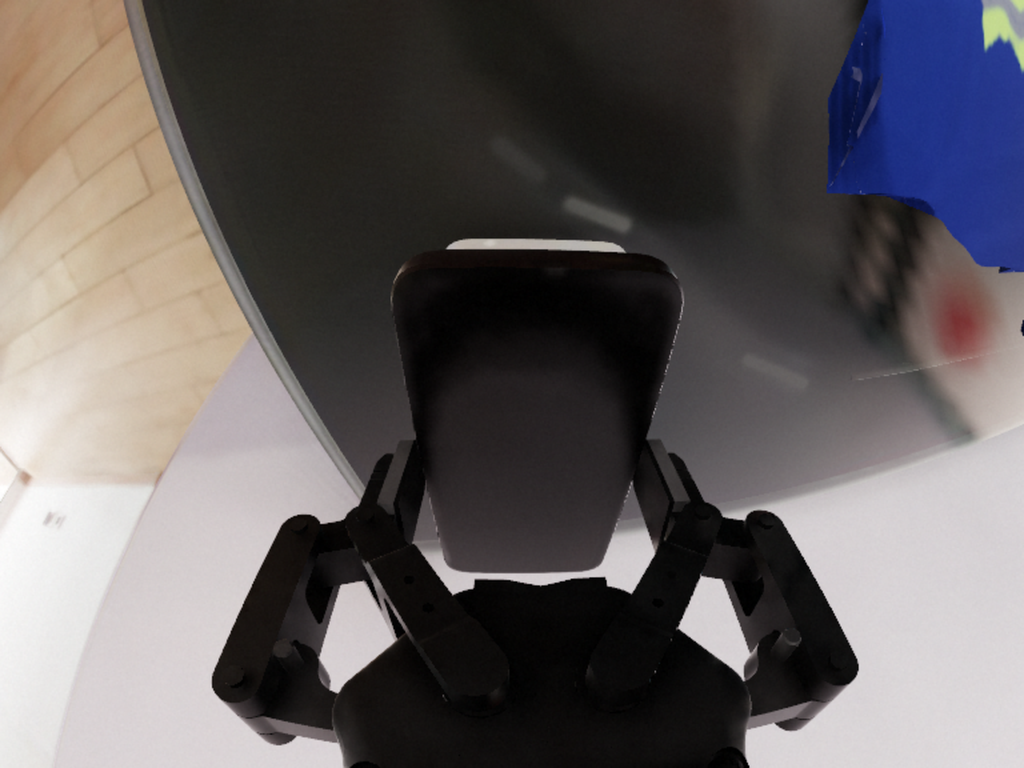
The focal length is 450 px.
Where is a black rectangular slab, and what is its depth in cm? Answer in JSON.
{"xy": [494, 378], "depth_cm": 12.8}
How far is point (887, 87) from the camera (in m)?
0.09
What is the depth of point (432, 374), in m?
0.13
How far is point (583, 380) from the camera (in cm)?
12.8
